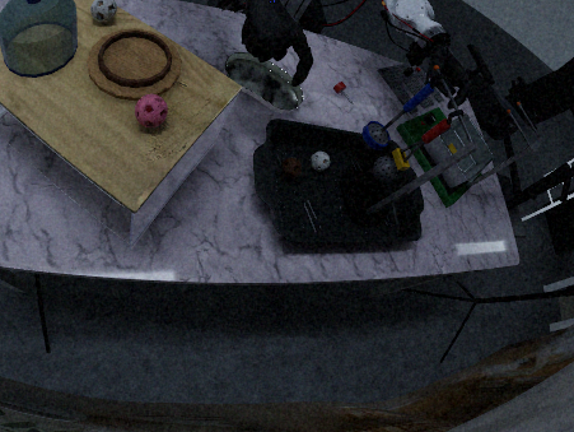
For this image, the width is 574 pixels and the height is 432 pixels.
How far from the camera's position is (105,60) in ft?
1.329

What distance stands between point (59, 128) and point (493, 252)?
42.93 inches

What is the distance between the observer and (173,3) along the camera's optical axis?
0.749 meters

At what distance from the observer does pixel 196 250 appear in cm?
57.6

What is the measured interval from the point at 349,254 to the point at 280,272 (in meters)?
0.159

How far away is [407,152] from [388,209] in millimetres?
210

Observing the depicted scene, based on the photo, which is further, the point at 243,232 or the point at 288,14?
the point at 243,232

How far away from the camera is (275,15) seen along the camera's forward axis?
1.480 feet

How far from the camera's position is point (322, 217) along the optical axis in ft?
2.317

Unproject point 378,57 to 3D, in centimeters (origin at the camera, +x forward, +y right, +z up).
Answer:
(102.3, 30.0, 49.6)

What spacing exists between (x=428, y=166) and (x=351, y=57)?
0.387 m

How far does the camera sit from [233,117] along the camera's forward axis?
70.1 cm

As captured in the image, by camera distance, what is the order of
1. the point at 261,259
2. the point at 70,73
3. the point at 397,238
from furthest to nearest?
the point at 397,238
the point at 261,259
the point at 70,73

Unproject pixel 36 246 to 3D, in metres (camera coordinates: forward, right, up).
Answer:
(0.457, -0.391, -0.056)

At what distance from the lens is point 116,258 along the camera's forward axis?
512 millimetres

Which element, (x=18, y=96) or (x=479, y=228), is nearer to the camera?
(x=18, y=96)

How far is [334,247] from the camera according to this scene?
696 mm
